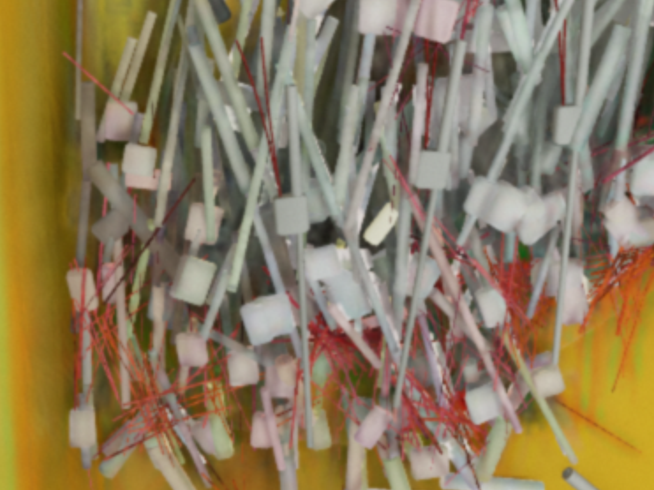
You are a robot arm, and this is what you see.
Which is the more faraway one, the grey connector at (295, 222) or the pale cylinder at (526, 489)?
The pale cylinder is further.
Which is the more faraway one, the white connector at (436, 178) or the surface at (131, 475)?
The surface at (131, 475) is further.
Depth to the surface at (263, 196), please. In inches, please.
The surface at (263, 196) sits about 8.0 inches away.
Tell me how far into the scene the surface at (32, 400) sits, measured from the camera. In inches, please.
It's 7.8 inches away.
